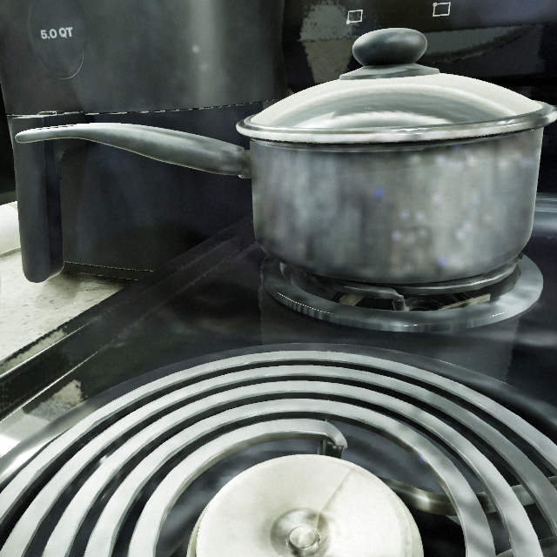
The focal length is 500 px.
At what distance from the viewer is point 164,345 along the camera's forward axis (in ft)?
0.86

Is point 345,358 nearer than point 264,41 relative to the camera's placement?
Yes

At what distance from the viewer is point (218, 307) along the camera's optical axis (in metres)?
0.30

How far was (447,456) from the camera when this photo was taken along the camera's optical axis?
207 millimetres

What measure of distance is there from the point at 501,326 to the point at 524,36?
26.3 cm

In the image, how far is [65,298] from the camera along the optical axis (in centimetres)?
45.7

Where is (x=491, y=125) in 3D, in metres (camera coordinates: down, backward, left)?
(-0.073, -0.240, -0.102)

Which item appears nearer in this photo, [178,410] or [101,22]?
[178,410]

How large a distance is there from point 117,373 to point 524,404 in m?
0.18

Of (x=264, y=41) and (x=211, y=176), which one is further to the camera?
(x=264, y=41)

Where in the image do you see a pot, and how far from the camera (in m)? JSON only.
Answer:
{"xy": [465, 206], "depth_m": 0.258}

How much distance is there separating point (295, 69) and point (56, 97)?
0.22 m

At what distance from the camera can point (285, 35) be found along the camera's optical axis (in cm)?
46.5

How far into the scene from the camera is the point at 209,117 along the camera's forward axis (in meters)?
0.41

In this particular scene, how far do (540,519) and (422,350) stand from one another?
0.286ft

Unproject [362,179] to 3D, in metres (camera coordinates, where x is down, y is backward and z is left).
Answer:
(-0.051, -0.257, -0.043)

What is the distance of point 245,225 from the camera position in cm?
41.3

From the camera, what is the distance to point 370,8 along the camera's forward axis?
433mm
